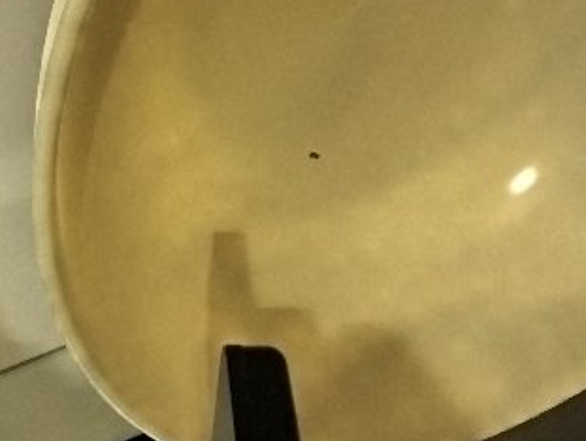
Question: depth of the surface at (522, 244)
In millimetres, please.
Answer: The range from the camera to the surface at (522, 244) is 192mm.

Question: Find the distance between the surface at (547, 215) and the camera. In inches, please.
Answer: The surface at (547, 215) lies at roughly 7.5in from the camera.

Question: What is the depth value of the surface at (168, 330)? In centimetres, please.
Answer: The estimated depth of the surface at (168, 330) from the camera is 15.0cm.

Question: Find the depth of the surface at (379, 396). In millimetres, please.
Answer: In this image, the depth of the surface at (379, 396) is roughly 175mm.

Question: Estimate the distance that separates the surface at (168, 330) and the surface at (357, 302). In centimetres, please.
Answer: The distance from the surface at (168, 330) to the surface at (357, 302) is 5.0cm.

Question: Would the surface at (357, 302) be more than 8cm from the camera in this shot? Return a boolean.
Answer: True

